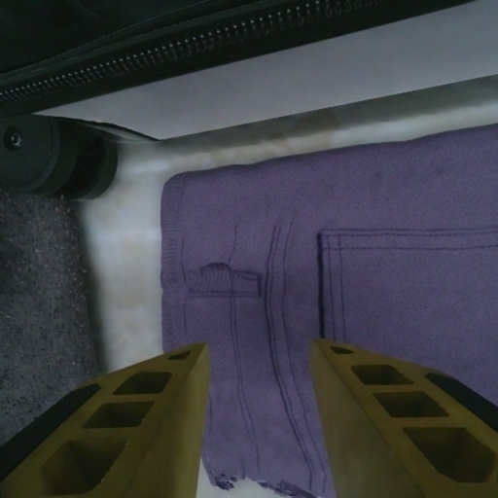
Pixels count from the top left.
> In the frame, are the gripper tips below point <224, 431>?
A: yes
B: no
B
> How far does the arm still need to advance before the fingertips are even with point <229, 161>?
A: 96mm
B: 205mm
A
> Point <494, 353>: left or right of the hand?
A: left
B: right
B
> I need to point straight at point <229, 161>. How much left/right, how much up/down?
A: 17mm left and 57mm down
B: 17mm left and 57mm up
B
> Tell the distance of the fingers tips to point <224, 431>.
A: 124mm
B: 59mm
A
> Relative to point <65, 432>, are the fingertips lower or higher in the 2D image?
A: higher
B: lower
A
